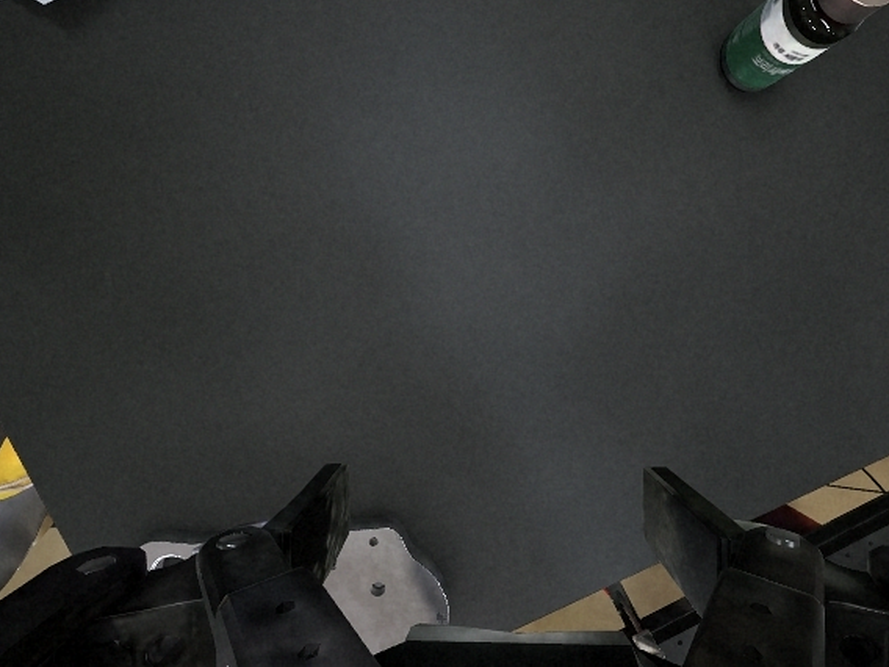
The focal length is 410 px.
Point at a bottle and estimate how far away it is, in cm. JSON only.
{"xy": [748, 61], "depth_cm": 36.5}
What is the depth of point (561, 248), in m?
0.393
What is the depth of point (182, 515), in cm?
37.2
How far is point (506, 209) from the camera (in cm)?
38.4
